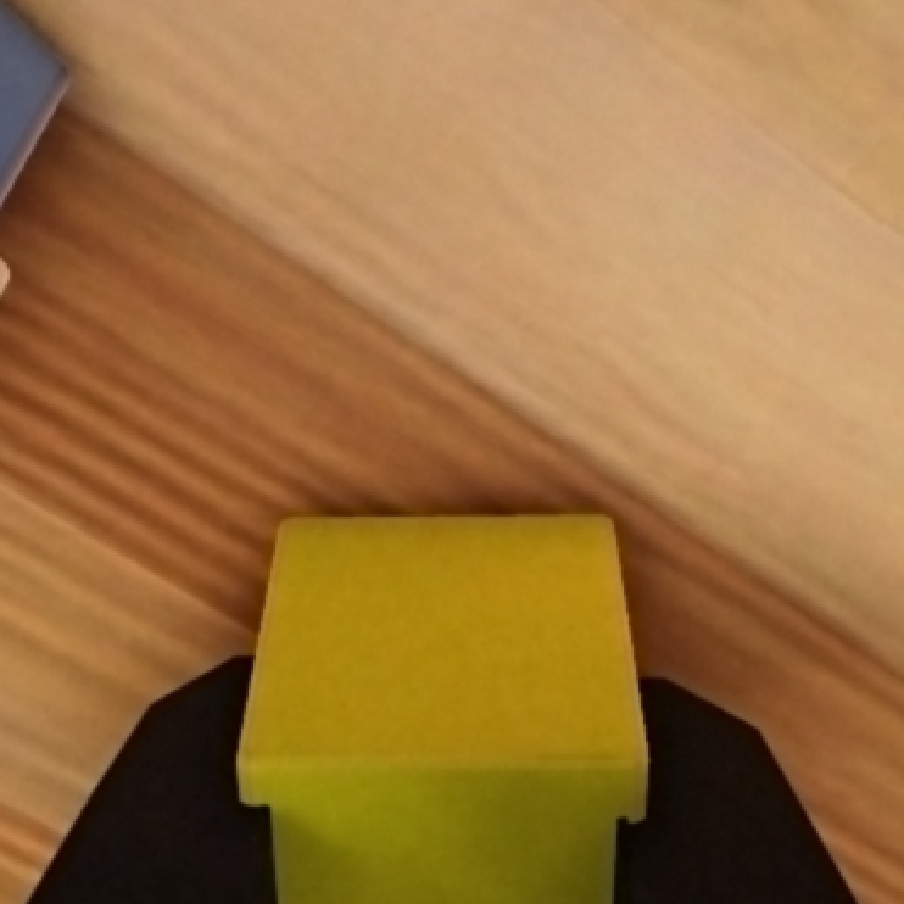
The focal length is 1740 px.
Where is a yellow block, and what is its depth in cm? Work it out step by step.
Position in the image: (498, 698)
Edges: (238, 785), (647, 781)
Size in pixels = sqrt((647 - 238)^2 + (785 - 781)^2) = 409 px
True size: about 2.8 cm
Distance from the camera = focal length * true size / size in pixels = 1740 * 2.8 / 409 = 11.9 cm
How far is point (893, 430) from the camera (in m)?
0.139
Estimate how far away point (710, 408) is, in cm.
13.8
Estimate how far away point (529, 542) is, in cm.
13.9
